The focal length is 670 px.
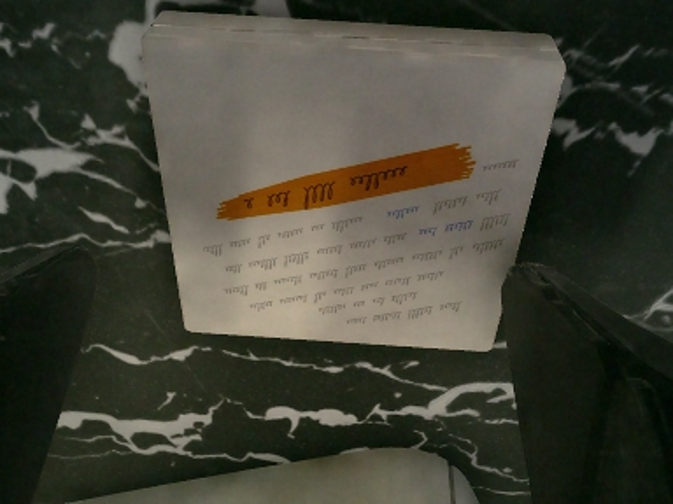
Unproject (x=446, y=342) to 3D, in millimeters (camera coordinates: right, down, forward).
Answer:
(27, 23, 167)

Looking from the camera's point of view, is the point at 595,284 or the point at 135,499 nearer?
the point at 595,284

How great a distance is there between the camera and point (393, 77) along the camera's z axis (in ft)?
0.406

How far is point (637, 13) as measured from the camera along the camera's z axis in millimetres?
127

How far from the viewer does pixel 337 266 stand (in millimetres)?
153

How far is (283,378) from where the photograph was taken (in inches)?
7.89

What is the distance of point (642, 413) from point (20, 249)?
5.99 inches

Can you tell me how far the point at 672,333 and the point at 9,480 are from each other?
6.31 inches

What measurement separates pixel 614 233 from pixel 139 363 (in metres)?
0.137

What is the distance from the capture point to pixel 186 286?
0.160 metres

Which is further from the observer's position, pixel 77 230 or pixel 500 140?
pixel 77 230

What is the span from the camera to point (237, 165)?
13.8 centimetres

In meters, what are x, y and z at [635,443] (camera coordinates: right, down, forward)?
(0.038, 0.024, 0.085)

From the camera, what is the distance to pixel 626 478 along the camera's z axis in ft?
0.286

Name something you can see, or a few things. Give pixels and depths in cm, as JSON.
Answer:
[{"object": "white square block", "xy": [396, 193], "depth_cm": 14.0}]

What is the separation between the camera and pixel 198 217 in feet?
0.483

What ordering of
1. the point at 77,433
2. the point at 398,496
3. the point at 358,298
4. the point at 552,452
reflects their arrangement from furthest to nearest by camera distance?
the point at 77,433, the point at 398,496, the point at 358,298, the point at 552,452

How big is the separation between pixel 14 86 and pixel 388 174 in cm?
8.2
